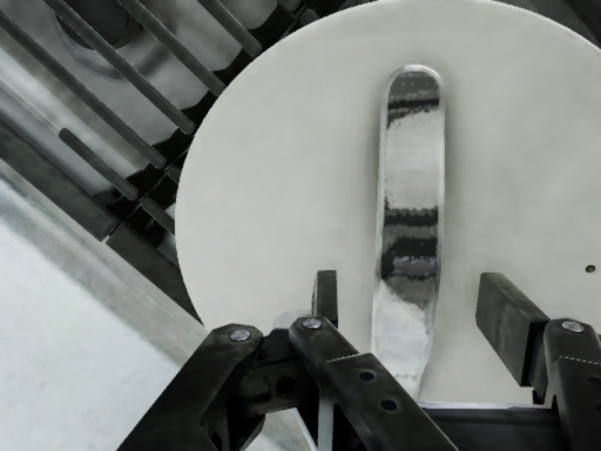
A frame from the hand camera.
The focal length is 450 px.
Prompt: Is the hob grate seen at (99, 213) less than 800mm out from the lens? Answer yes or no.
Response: Yes.

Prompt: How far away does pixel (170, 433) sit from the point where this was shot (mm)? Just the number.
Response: 82

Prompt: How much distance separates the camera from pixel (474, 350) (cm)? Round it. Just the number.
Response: 20

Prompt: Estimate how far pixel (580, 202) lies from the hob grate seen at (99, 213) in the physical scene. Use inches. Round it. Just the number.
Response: 12

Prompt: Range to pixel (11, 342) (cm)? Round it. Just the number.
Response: 30

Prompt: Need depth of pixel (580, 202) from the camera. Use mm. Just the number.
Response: 166

